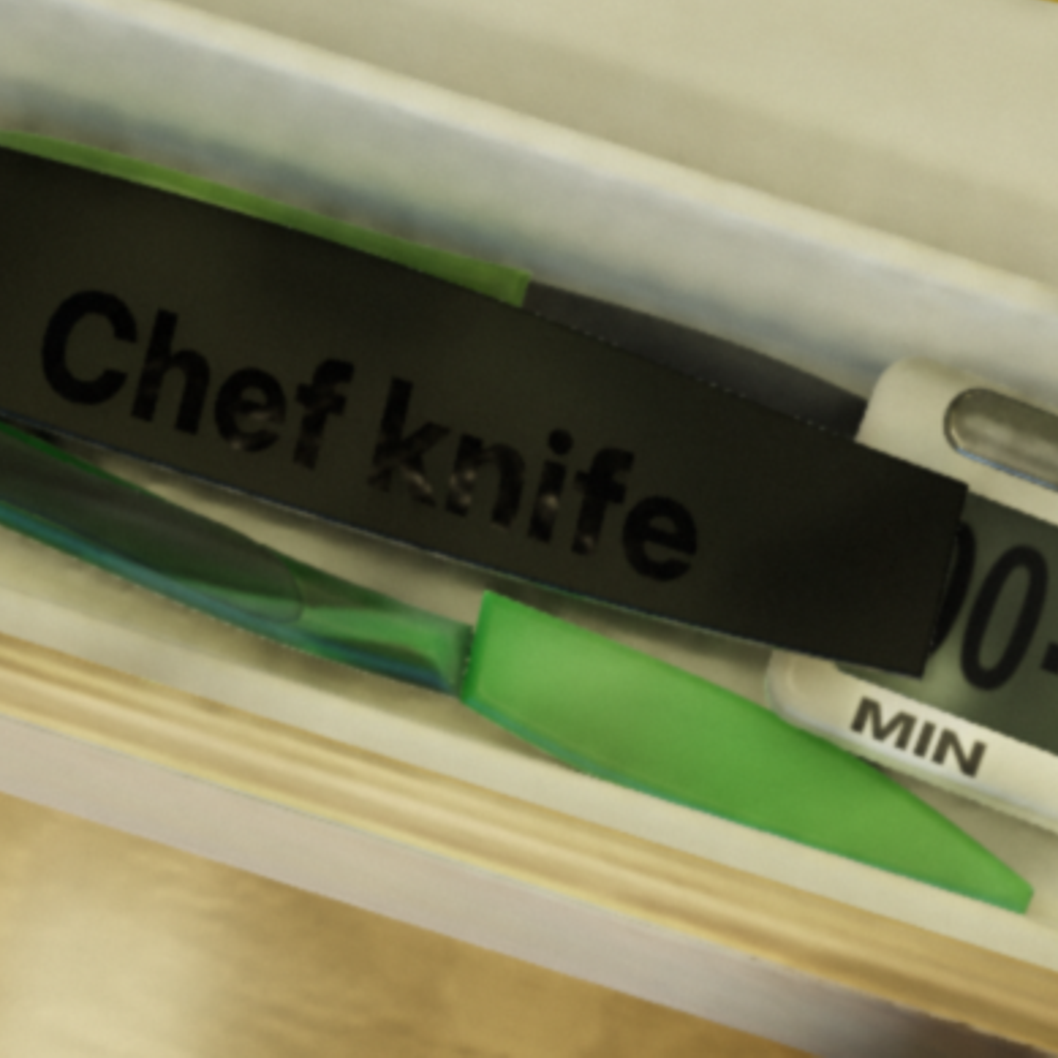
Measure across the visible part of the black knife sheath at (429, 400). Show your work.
Physical size ≈ 4.2 cm
Edge pixels: (384, 541), (466, 288)
Apparent size = sqrt((466 - 384)^2 + (541 - 288)^2) = 266 px
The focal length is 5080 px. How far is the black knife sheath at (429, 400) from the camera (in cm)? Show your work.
Depth = focal length * physical size / apparent size = 5080 * 4.2 / 266 = 80.2 cm
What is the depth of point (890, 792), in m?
0.788
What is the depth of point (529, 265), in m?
0.810
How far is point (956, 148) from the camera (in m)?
0.816
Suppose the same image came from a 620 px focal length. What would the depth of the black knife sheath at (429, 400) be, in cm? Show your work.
Depth = focal length * physical size / apparent size = 620 * 4.2 / 266 = 9.8 cm
